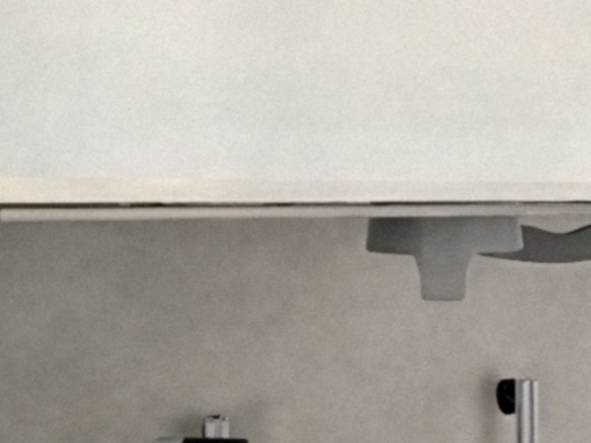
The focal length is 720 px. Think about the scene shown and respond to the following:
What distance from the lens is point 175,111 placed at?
0.344ft

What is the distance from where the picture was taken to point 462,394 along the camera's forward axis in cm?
83.1

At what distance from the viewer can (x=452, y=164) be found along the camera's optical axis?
11.1 centimetres

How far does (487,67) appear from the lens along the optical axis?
0.11 meters

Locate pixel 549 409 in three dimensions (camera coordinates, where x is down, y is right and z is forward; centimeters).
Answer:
(23.9, 31.9, 85.0)

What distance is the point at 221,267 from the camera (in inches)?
30.96

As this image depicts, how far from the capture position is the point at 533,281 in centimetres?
84.3

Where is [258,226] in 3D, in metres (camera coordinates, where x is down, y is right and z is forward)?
(0.006, -0.029, 0.791)

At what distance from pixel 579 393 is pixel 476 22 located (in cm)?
85.4

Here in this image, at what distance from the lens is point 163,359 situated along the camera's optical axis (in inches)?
30.70

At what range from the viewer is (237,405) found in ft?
2.60

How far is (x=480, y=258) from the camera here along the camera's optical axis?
2.727 ft

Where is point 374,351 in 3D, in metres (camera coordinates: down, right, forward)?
(0.147, 0.094, 0.813)
